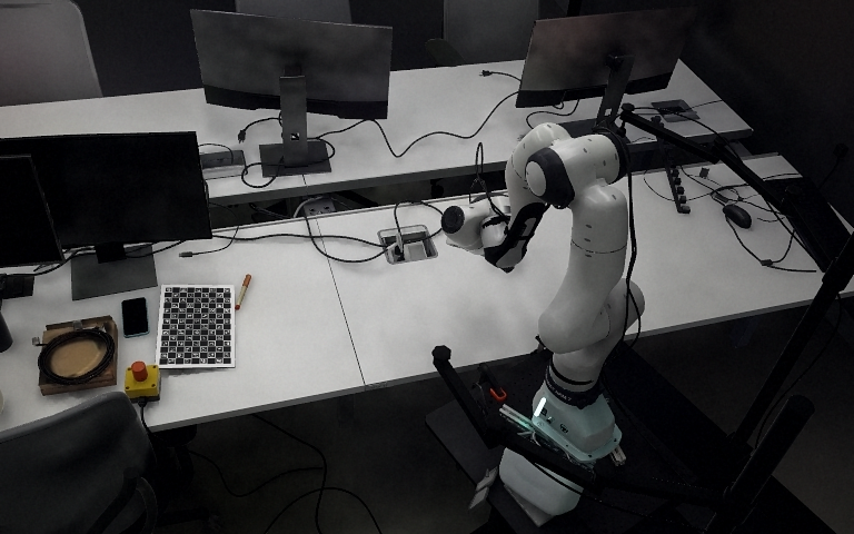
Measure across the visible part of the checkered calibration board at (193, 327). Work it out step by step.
True size ≈ 20.0 cm
Endpoints: (157, 327), (234, 327)
Size in pixels = 234 − 157 = 77 px
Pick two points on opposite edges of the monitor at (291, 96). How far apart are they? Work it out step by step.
True size ≈ 60.7 cm
Endpoints: (203, 89), (387, 105)
Size in pixels = √((387 − 203)² + (105 − 89)²) = 185 px
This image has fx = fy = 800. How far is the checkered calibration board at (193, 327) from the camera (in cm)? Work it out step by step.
Depth = focal length × true size ÷ size in pixels = 800 × 20.0 ÷ 77 = 207.8 cm
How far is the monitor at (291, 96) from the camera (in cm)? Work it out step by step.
Depth = focal length × true size ÷ size in pixels = 800 × 60.7 ÷ 185 = 262.5 cm
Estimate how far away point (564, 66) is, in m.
2.705
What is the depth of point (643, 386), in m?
2.059
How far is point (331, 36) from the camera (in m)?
2.442
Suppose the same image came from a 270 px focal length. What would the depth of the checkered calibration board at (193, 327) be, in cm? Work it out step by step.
Depth = focal length × true size ÷ size in pixels = 270 × 20.0 ÷ 77 = 70.1 cm
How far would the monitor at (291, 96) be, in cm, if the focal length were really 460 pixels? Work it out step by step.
Depth = focal length × true size ÷ size in pixels = 460 × 60.7 ÷ 185 = 150.9 cm
